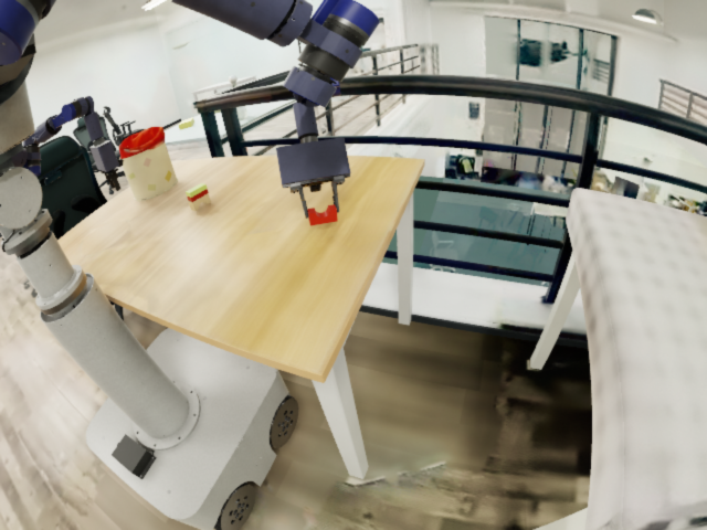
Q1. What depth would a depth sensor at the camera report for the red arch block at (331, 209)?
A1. Its depth is about 69.6 cm.

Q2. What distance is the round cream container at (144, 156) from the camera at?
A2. Approximately 96.5 cm.

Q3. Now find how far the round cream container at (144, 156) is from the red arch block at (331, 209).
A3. Close to 78.3 cm.

